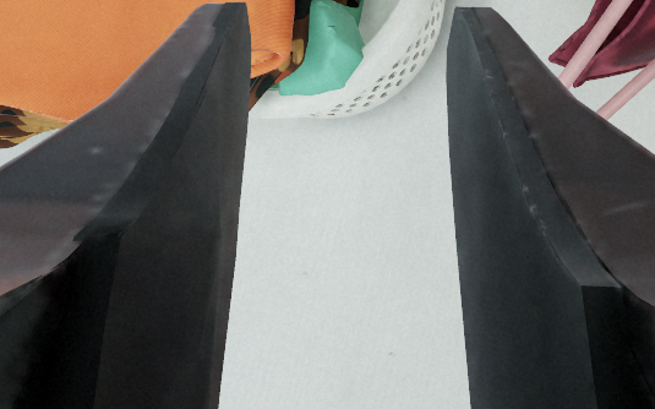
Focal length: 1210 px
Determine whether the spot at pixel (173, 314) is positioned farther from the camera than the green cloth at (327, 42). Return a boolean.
false

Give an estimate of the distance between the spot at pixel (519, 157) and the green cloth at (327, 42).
0.50 m

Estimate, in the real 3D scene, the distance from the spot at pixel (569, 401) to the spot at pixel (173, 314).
0.03 m

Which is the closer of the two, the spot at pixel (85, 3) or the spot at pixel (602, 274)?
the spot at pixel (602, 274)

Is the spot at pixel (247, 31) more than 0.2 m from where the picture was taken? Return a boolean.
false

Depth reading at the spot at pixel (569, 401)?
0.08 m

